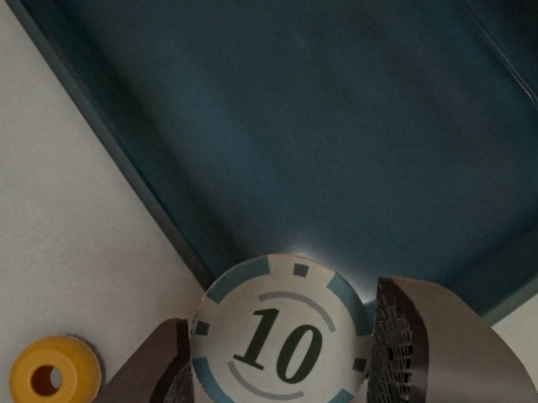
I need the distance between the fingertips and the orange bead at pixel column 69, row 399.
about 11.0 centimeters
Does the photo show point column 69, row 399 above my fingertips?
no
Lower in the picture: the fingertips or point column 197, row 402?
point column 197, row 402
